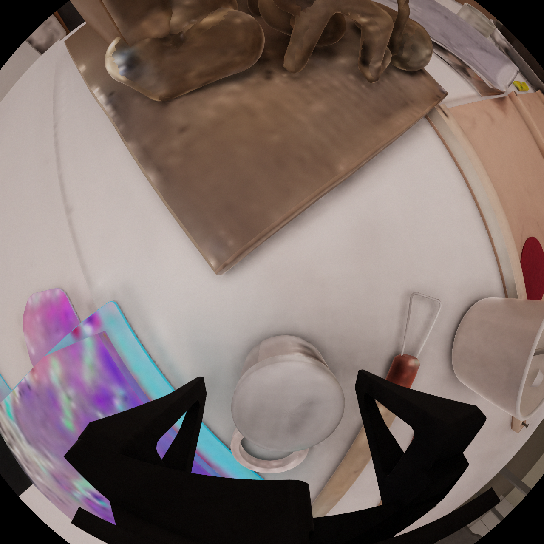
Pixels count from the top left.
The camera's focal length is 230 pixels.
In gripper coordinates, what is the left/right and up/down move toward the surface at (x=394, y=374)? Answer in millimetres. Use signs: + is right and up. 86, -18
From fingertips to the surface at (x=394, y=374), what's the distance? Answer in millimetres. 90
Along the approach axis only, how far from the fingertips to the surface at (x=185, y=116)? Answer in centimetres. 5.3
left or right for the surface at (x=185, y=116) left
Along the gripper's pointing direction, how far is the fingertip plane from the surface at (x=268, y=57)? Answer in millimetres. 68
